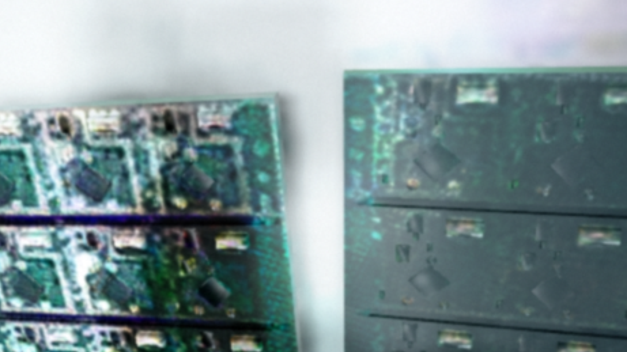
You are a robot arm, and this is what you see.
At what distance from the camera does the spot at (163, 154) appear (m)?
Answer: It's roughly 0.099 metres from the lens.
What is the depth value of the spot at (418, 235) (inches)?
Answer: Close to 4.0 inches.
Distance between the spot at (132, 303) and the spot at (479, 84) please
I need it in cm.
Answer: Just about 7.8 centimetres.
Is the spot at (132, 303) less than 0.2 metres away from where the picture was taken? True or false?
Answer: true
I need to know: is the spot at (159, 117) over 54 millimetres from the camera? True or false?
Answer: true
